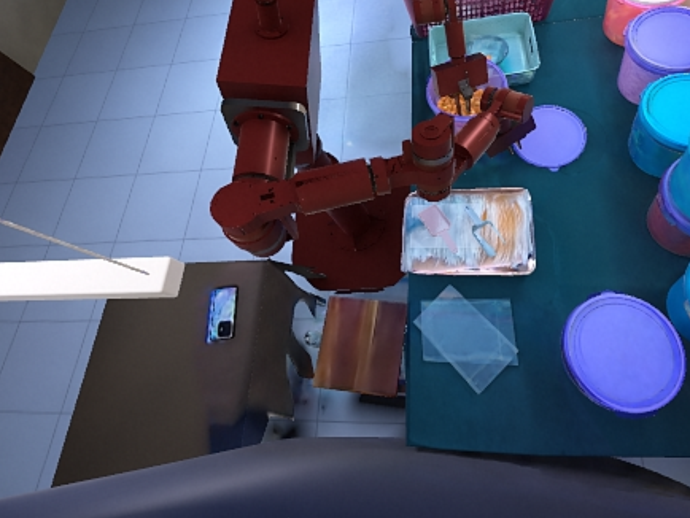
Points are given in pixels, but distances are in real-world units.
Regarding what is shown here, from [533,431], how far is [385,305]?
0.613m

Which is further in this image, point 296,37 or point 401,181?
point 296,37

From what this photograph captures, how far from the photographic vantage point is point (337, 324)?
58.75 inches

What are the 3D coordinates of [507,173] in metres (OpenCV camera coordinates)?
(0.464, -0.247, 1.129)

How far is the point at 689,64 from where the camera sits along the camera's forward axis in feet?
2.849

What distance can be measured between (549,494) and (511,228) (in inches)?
21.34

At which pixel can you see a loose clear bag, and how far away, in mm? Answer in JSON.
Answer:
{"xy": [460, 339], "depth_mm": 1052}

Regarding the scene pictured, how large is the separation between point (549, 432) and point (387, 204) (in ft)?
3.594

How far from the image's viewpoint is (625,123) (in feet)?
3.487

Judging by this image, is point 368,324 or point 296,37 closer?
point 296,37

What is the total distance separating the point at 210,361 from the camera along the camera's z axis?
55.88 inches

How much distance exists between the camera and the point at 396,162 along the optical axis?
0.709 m

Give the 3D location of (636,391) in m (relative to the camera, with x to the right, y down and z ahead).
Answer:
(0.537, 0.235, 0.760)

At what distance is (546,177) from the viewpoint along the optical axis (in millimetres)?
1094

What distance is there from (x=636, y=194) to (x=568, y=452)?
0.642 metres

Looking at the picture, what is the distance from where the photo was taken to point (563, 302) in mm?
1003

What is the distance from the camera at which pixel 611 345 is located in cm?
79.0

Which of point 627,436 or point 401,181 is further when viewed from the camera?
point 627,436
